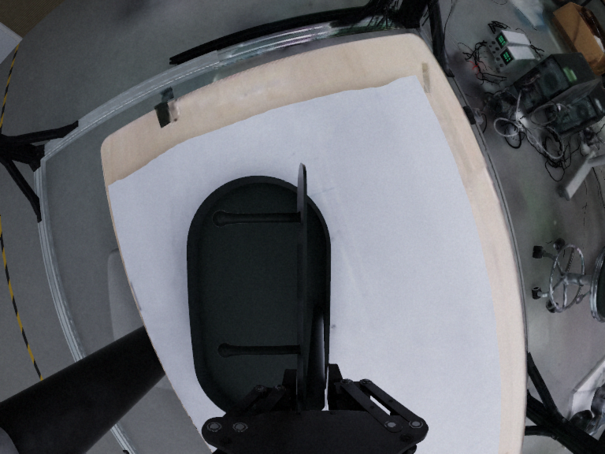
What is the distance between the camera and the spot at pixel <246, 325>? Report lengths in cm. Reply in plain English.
The camera sees the spot at pixel <246, 325> at a depth of 30.6 cm.
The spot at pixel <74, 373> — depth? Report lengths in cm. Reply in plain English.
Seen from the camera, the spot at pixel <74, 373> lies at a depth of 27.6 cm.
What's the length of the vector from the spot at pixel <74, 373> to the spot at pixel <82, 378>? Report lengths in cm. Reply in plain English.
The distance from the spot at pixel <74, 373> to the spot at pixel <82, 378> is 1.7 cm.
